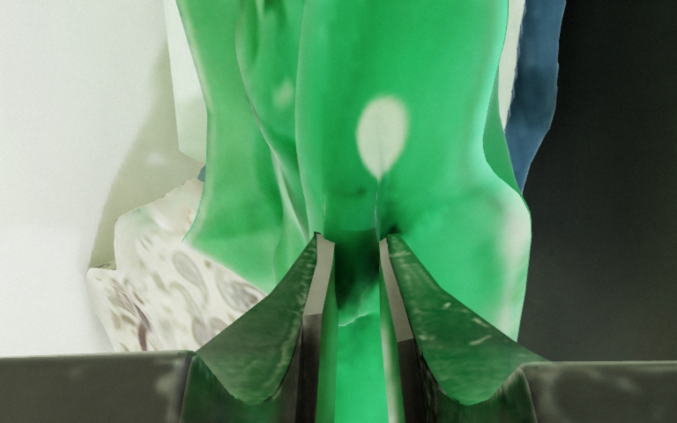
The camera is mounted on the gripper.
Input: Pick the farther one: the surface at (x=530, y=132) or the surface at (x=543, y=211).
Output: surface at (x=543, y=211)
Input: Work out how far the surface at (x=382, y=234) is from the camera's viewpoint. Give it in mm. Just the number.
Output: 157
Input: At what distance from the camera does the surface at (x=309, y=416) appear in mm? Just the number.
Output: 86
